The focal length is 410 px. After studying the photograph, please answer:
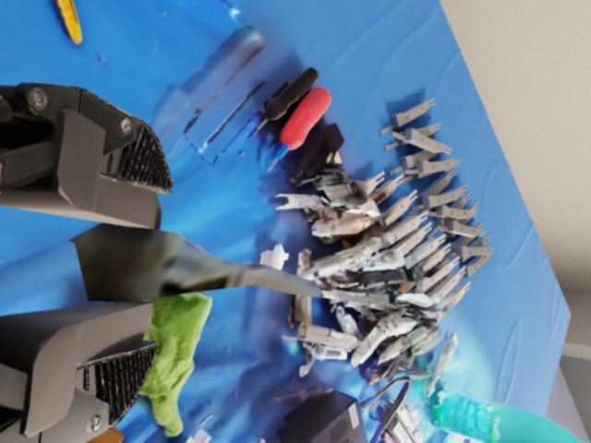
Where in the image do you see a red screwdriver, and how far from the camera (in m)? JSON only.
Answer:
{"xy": [295, 132], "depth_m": 0.426}

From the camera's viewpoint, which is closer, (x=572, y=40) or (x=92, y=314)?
(x=92, y=314)

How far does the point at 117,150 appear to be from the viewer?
141 millimetres

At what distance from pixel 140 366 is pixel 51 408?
0.051 meters

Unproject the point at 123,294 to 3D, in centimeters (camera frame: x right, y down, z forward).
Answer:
(-7.5, 3.2, 18.0)

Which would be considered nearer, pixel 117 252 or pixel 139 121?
pixel 139 121

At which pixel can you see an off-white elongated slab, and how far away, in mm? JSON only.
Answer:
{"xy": [378, 337], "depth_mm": 486}

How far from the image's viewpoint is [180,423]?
348 millimetres

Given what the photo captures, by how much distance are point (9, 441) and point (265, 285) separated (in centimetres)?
10.8

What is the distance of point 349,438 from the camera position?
43.1cm

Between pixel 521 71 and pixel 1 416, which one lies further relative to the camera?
pixel 521 71

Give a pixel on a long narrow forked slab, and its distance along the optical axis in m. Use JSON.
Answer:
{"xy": [440, 293], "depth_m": 0.606}

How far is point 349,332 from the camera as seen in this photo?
1.570ft

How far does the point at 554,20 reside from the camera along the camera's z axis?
5.145 ft

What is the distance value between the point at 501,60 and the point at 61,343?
203.7 centimetres

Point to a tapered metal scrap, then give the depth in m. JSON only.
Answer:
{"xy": [156, 271], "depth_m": 0.183}

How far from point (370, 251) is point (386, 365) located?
0.516 ft

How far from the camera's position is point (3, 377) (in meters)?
0.097

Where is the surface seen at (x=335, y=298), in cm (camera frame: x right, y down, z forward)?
(4.5, 8.7, 46.5)

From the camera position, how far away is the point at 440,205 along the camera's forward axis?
0.623m

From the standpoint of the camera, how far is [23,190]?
0.369 feet
